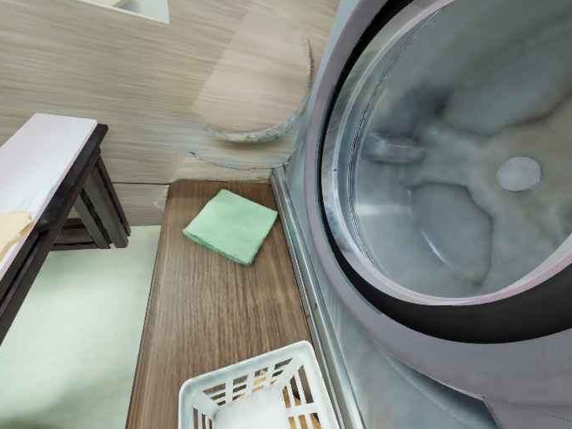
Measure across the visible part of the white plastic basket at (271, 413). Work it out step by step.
Real size ≈ 10.5 cm
Endpoints: (179, 393), (327, 393)
Size in pixels = 327 - 179 = 148 px
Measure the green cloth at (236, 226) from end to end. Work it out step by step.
Real size ≈ 10.2 cm
Endpoints: (201, 209), (263, 240)
Size in pixels = √((263 - 201)² + (240 - 209)²) = 69 px
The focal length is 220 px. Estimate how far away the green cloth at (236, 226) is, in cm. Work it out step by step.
Distance = focal length × real size / size in pixels = 220 × 10.2 / 69 = 32.5 cm
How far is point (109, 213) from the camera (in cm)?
32.7
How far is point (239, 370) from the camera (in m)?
0.166
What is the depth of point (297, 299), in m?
0.280
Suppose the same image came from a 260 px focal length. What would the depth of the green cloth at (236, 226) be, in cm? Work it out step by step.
Distance = focal length × real size / size in pixels = 260 × 10.2 / 69 = 38.4 cm
